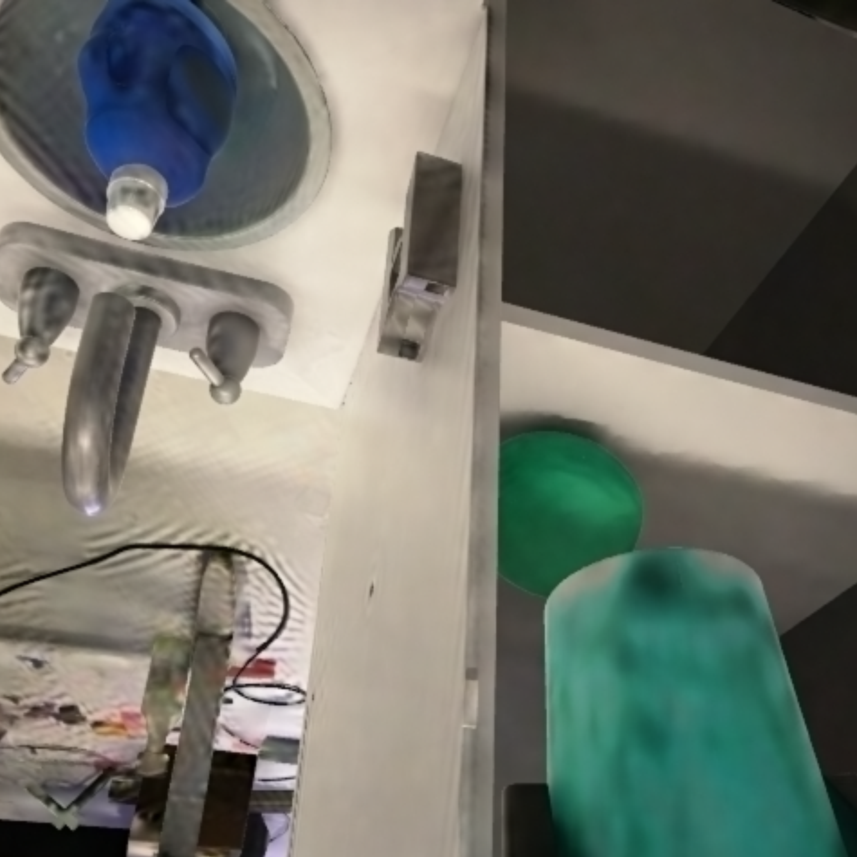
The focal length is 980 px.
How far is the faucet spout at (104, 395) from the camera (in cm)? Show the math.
True size ~ 9.6 cm
Opposite edges: (77, 510), (128, 299)
Size in the image = sqrt((128 - 77)**2 + (510 - 299)**2) = 217 px
Depth = focal length * true size / size in the image = 980 * 9.6 / 217 = 43.4 cm
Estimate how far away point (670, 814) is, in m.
0.133
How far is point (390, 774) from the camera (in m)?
0.308
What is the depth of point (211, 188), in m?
0.522
